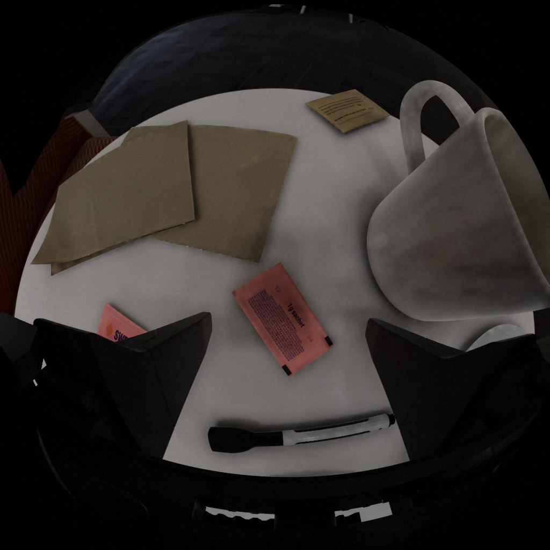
depth from camera for the brown paper seen at (246, 198)
[1] 8.5 cm
[2] 15.0 cm
[2] 15.0 cm
depth from camera for the pink packet seen at (294, 334)
[1] 27.1 cm
[2] 19.1 cm
[3] 13.4 cm
[3] 13.4 cm
depth from camera for the tan packet seen at (344, 106)
[1] 39.9 cm
[2] 25.4 cm
[3] 16.1 cm
[4] 10.3 cm
[3] 16.1 cm
depth from camera for the spot at pixel (341, 506)
[1] 7.4 cm
[2] 4.1 cm
[3] 2.3 cm
[4] 13.5 cm
[3] 2.3 cm
depth from camera for the marker seen at (374, 423)
[1] 6.4 cm
[2] 11.7 cm
[3] 1.9 cm
[4] 3.5 cm
[2] 11.7 cm
depth from camera for the spot at pixel (373, 435)
[1] 12.4 cm
[2] 17.9 cm
[1] 12.4 cm
So how far is the brown paper seen at (246, 198) from the spot at pixel (341, 506)?
[1] 15.9 cm
[2] 27.4 cm
[1] 15.9 cm
